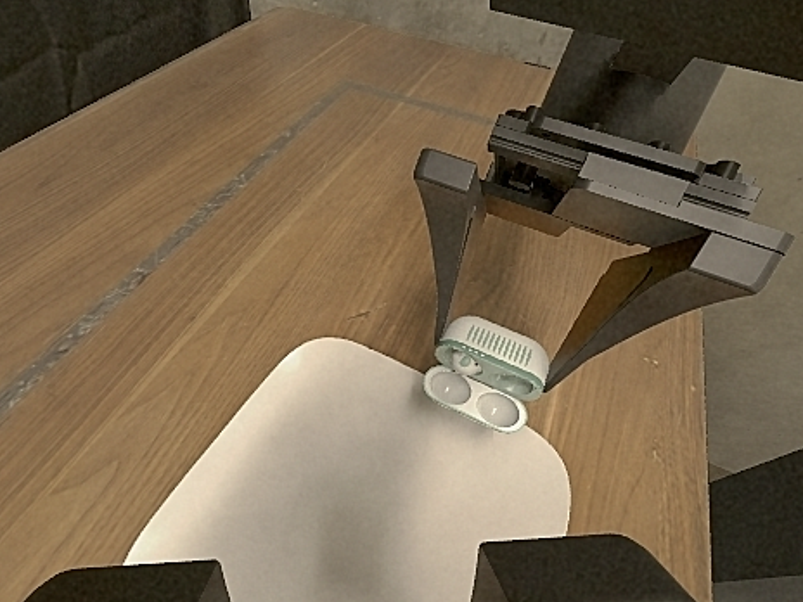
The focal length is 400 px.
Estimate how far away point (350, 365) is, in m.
0.290
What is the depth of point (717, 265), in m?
0.115
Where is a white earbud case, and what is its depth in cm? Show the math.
Location: (513, 372)
Edges: (436, 350), (539, 396)
Size in pixels = √((539 - 436)² + (396 - 350)²) = 113 px
Actual size ≈ 6.0 cm
Depth = focal length × actual size / size in pixels = 400 × 6.0 / 113 = 21.2 cm
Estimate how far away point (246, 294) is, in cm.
34.7
